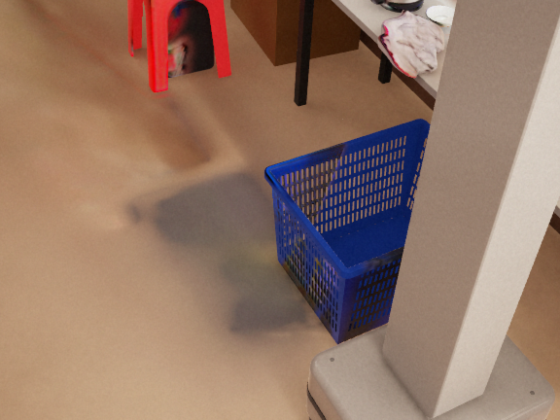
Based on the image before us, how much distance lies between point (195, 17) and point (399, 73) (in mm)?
911

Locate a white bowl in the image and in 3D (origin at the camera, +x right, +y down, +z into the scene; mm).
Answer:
(445, 15), at (508, -598, 2375)

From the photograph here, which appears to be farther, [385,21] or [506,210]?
[385,21]

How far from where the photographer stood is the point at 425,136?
2549 millimetres

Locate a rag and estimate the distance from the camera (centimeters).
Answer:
(408,56), 218.2 centimeters

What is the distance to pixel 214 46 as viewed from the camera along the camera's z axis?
3.256 m

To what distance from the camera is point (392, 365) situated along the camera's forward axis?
6.384 feet

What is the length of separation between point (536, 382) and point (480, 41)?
103.2 cm

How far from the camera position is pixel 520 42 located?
1.189 meters

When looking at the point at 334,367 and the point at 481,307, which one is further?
the point at 334,367

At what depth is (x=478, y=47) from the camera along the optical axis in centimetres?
128.1

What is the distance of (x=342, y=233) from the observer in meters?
2.691

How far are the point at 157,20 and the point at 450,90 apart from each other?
193.3 centimetres

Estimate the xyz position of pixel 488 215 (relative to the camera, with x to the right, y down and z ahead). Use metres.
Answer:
(0.376, 0.010, 1.395)

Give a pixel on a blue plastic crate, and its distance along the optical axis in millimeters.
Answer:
(353, 277), 2122 millimeters

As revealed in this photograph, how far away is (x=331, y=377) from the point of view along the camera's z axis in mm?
1939

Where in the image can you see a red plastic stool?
(158, 79)

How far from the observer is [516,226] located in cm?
142.9

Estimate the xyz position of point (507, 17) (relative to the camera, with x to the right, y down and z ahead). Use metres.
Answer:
(0.352, -0.299, 1.199)

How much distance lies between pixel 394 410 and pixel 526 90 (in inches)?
37.53

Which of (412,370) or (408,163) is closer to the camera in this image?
(412,370)
